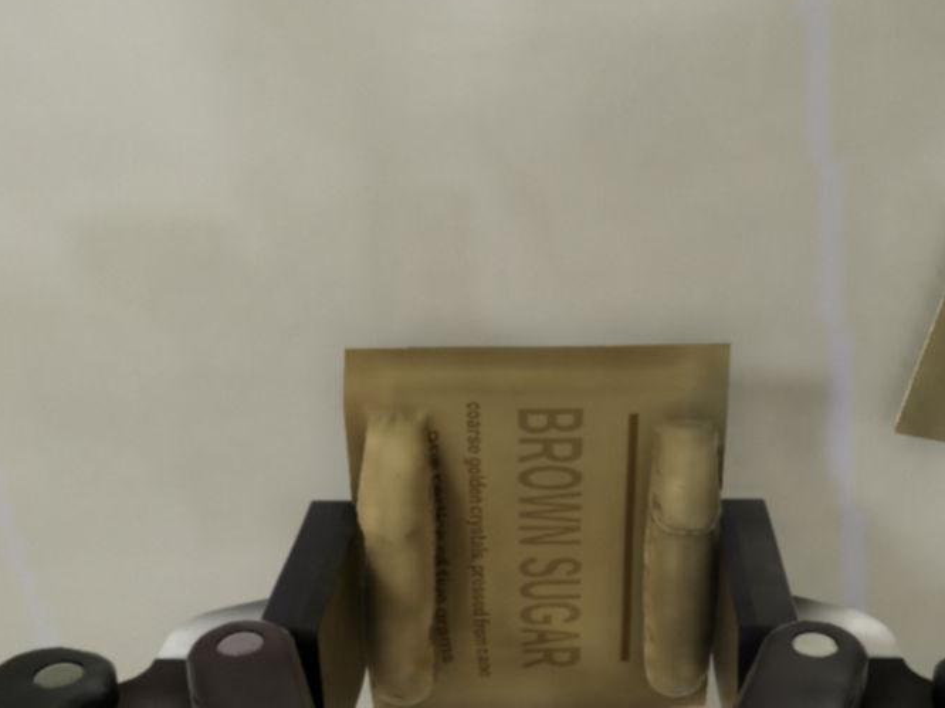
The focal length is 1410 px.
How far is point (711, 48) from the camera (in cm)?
20.9
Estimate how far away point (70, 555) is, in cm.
24.8
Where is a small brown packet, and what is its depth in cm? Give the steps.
Position in the image: (483, 498)
Opposite edges: (360, 525), (719, 525)
Span in the image = 719 − 360 = 359 px
True span ≈ 4.7 cm
Distance = focal length × true span ÷ span in the image = 1410 × 4.7 ÷ 359 = 18.5 cm
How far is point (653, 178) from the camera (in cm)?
21.8
